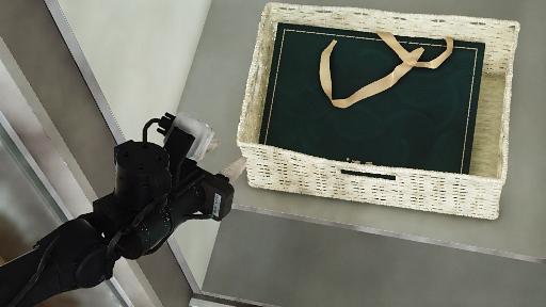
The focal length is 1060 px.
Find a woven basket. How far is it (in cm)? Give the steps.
Location: (494, 155)
Edge pixels: (245, 87), (508, 120)
Size in pixels = √((508 - 245)² + (120 - 87)²) = 265 px
Actual size ≈ 39.8 cm
Depth = focal length · actual size / size in pixels = 1060 · 39.8 / 265 = 159.2 cm
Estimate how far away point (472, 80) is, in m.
1.550
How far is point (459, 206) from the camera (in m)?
1.504
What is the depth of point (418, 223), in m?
1.536
